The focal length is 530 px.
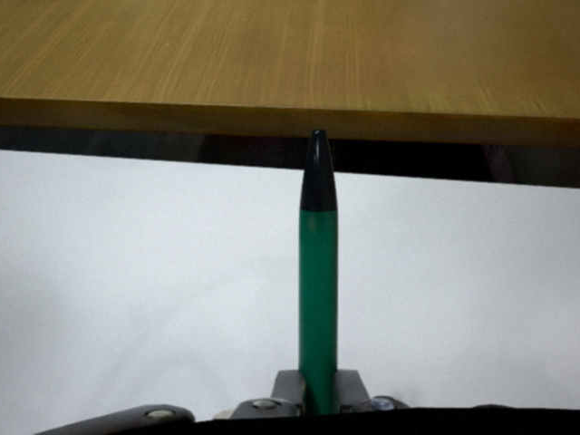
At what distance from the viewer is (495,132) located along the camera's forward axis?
44.3 cm

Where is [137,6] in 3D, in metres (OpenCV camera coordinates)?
(-0.169, -0.234, 0.592)

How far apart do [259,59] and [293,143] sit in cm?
115.1

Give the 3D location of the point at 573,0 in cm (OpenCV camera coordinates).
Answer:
(33.7, -25.8, 61.8)

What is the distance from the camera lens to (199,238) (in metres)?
0.329

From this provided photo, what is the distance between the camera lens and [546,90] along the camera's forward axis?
462 mm

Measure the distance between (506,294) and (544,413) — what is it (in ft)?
0.999

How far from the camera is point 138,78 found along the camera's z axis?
1.552 ft

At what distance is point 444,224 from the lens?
0.338 m

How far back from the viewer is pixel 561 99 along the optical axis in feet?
1.478

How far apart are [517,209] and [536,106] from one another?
0.141 metres

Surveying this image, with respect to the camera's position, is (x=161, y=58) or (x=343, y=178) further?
(x=161, y=58)

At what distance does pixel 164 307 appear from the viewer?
0.953 feet

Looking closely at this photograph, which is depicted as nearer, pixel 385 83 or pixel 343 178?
pixel 343 178

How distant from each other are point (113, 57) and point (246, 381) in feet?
1.200

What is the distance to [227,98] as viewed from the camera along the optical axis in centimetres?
44.9

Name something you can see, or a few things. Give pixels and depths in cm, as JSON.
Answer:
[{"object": "green pen", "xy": [311, 329], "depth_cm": 13.2}]

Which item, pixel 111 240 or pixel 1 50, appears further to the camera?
pixel 1 50
